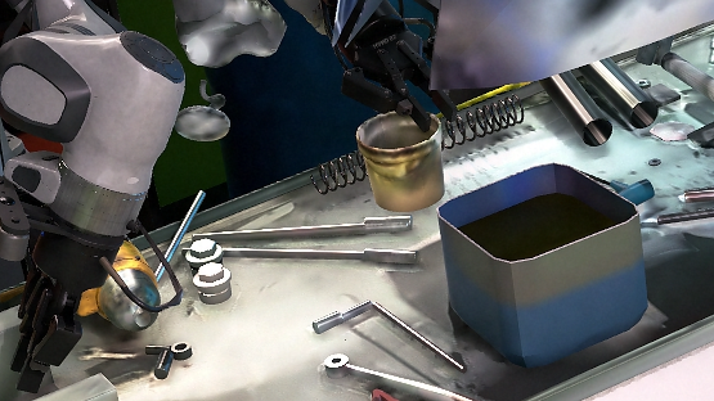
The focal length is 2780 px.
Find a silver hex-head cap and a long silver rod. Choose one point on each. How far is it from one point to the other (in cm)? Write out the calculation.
Silver hex-head cap: at (209, 274), depth ≈ 288.1 cm
Long silver rod: at (393, 222), depth ≈ 295.7 cm
Difference across the image ≈ 19.9 cm
Depth difference = 295.7 - 288.1 = 7.6 cm
Distance = √(difference across the image² + depth difference²) = √(19.9² + 7.6²) = 21.3 cm
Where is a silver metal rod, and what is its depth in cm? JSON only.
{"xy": [345, 255], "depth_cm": 292.2}
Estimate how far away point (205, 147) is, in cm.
457.0
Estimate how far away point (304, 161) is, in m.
4.028
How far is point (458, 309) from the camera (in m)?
2.768
